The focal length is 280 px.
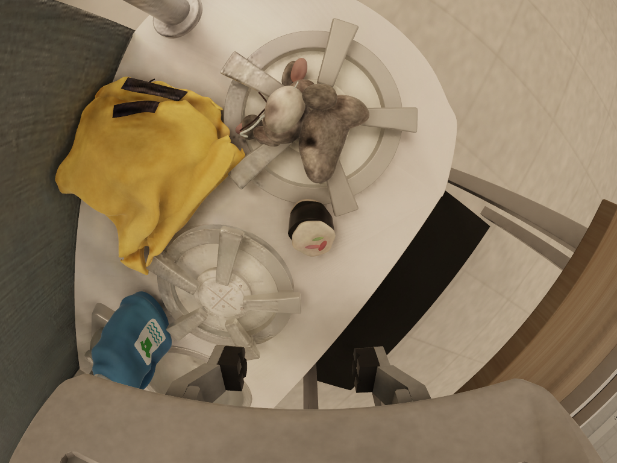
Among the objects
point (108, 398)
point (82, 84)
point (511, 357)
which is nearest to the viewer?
point (108, 398)

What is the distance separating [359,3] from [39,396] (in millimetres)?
540

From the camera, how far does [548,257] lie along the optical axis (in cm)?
45.9

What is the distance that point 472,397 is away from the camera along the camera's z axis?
0.252 feet

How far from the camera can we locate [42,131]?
123 mm

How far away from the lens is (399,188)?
0.213 m

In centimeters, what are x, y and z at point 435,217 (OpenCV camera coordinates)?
(36.7, -4.1, 74.7)

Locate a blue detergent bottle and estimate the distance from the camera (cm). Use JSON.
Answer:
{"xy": [147, 335], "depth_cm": 21.2}

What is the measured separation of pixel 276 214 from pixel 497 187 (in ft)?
1.279

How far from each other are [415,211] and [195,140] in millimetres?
179

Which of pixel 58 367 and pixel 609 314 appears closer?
pixel 609 314

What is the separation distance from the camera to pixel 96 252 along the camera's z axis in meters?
0.230

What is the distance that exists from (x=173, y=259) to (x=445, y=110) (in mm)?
257

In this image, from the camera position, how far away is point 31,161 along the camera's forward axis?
0.123 metres

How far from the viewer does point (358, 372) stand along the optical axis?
116 mm

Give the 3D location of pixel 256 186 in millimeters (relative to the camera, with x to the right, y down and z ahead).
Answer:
(-40, -35, 211)

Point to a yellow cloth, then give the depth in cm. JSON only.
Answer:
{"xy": [143, 133], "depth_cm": 16.9}

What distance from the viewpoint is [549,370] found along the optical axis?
17.8cm
